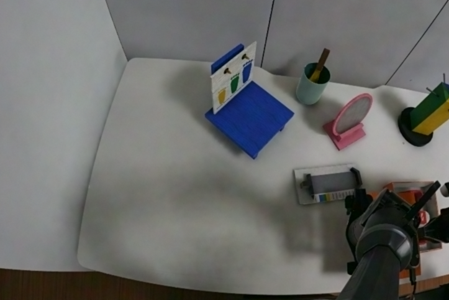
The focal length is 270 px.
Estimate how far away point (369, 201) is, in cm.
47.2
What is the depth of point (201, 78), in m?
0.732
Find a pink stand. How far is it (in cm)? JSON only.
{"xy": [340, 139], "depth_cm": 67.1}
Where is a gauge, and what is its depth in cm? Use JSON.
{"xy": [305, 182], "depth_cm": 60.2}
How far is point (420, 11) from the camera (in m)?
0.542
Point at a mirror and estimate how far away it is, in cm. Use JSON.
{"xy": [346, 121], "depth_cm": 65.1}
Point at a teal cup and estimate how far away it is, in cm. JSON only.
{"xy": [312, 93], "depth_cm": 67.2}
